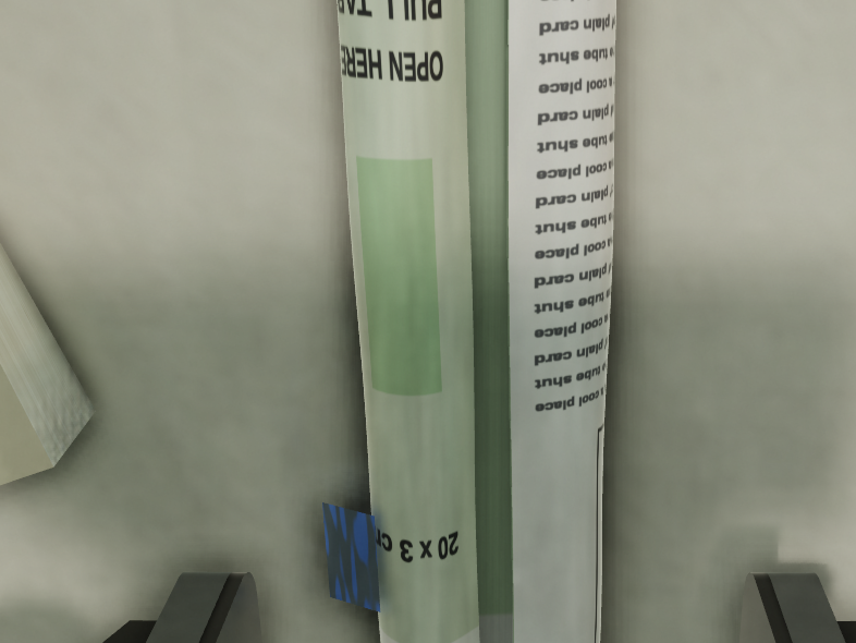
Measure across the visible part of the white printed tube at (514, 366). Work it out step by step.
Real size: about 2.5 cm
Endpoints: (361, 366), (606, 366)
Size in pixels = 606 - 361 = 245 px
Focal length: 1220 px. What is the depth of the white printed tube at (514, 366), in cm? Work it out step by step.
Depth = focal length * real size / size in pixels = 1220 * 2.5 / 245 = 12.4 cm
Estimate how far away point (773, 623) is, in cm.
11.7
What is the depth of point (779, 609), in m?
0.12
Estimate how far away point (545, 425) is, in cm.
12.2
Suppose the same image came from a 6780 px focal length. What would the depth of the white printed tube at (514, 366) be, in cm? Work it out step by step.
Depth = focal length * real size / size in pixels = 6780 * 2.5 / 245 = 69.2 cm
